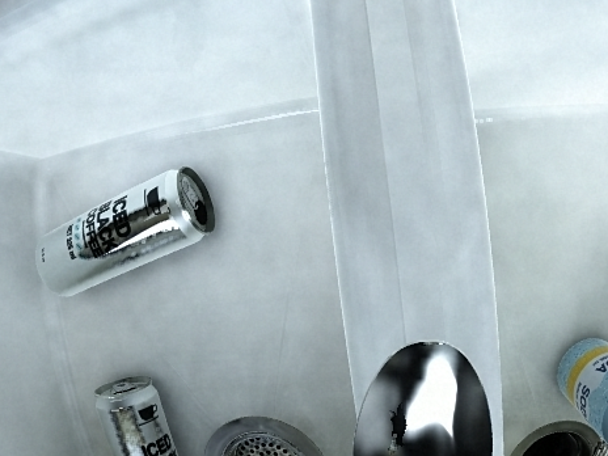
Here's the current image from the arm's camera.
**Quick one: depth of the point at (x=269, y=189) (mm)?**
Roughly 344mm

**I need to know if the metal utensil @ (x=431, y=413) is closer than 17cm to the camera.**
Yep

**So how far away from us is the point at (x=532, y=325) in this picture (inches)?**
Roughly 13.8in

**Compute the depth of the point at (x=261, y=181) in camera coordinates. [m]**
Roughly 0.345m

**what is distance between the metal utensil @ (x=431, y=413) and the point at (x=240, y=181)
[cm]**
Roughly 28.7cm

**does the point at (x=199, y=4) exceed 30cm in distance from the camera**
Nope

